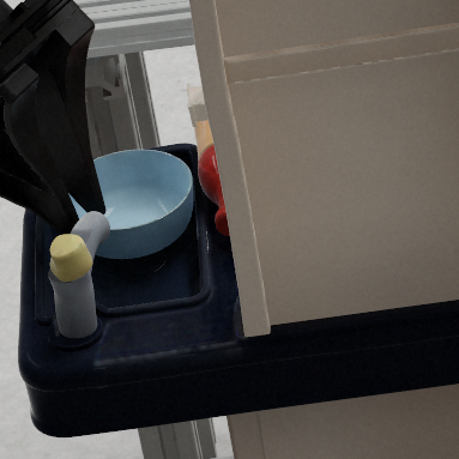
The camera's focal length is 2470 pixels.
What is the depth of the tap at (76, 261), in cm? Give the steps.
Actual size ≈ 6.3 cm
Endpoints: (66, 336), (83, 215)
Apparent size = √((83 − 66)² + (336 − 215)²) = 122 px
Distance from the camera = focal length × actual size ÷ apparent size = 2470 × 6.3 ÷ 122 = 127.5 cm
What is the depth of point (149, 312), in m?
1.235
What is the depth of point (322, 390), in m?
1.220
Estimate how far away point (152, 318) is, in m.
1.231
